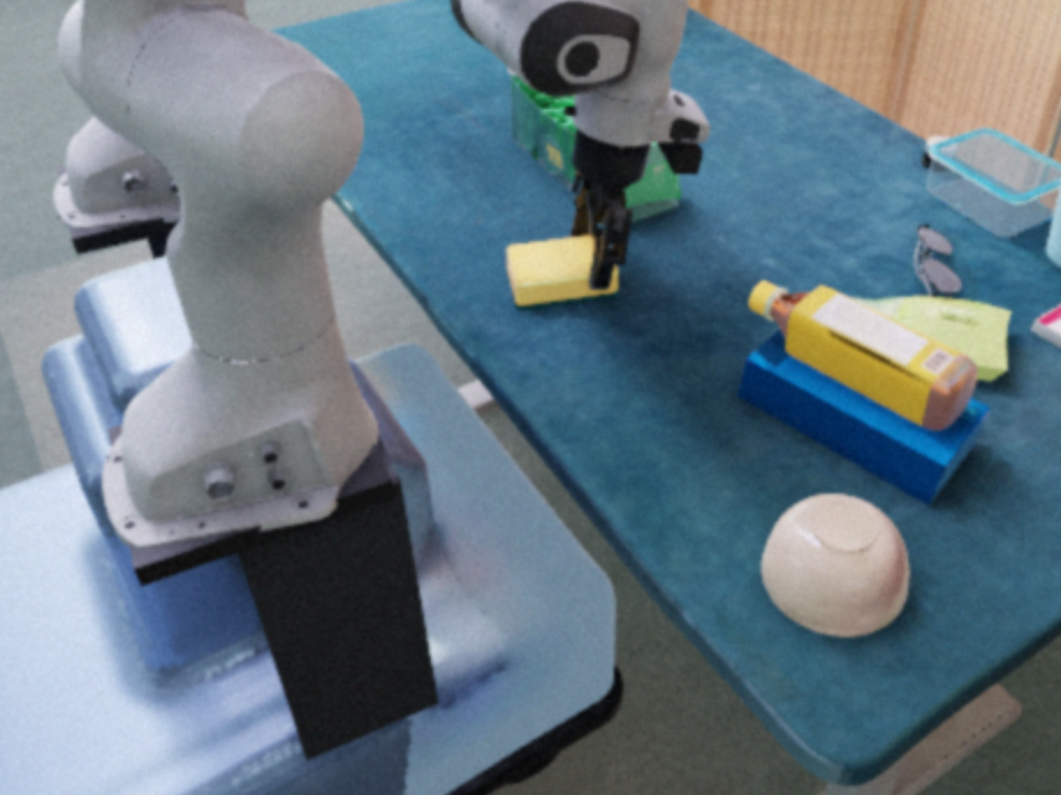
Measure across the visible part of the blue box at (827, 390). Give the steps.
True size ≈ 20.3 cm
Opposite edges: (752, 352), (963, 458)
Size in pixels = √((963 - 752)² + (458 - 352)²) = 236 px
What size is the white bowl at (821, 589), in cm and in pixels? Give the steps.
True size ≈ 10.8 cm
Opposite edges: (762, 565), (907, 565)
Size in pixels = 907 - 762 = 145 px
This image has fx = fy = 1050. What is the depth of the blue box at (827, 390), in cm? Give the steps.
Depth = focal length · true size / size in pixels = 1050 · 20.3 / 236 = 90.3 cm
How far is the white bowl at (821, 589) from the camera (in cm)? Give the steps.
Depth = focal length · true size / size in pixels = 1050 · 10.8 / 145 = 78.2 cm
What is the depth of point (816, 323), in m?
0.911
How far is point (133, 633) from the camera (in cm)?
117.2
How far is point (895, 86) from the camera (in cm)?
229.8
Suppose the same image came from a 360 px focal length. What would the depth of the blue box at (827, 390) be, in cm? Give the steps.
Depth = focal length · true size / size in pixels = 360 · 20.3 / 236 = 31.0 cm
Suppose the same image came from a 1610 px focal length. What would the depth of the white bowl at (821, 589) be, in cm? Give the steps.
Depth = focal length · true size / size in pixels = 1610 · 10.8 / 145 = 119.9 cm
